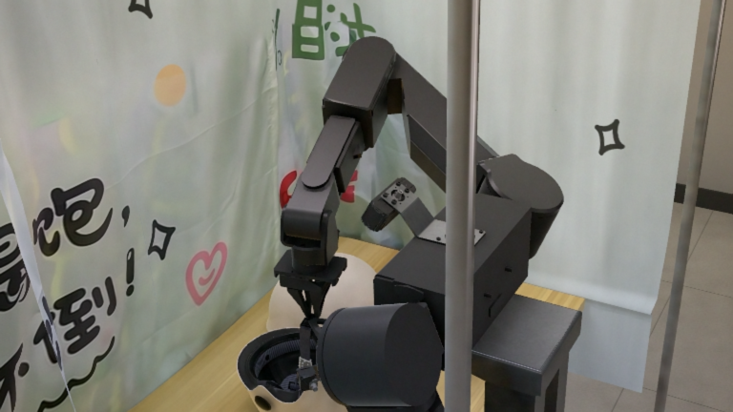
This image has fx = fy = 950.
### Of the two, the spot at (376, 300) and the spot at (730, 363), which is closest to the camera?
the spot at (376, 300)

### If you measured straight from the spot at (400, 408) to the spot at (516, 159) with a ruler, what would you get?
about 0.49 m

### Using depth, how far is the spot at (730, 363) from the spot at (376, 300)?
about 2.06 m

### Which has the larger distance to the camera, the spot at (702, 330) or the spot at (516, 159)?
the spot at (702, 330)

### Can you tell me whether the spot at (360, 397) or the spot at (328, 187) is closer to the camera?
the spot at (360, 397)

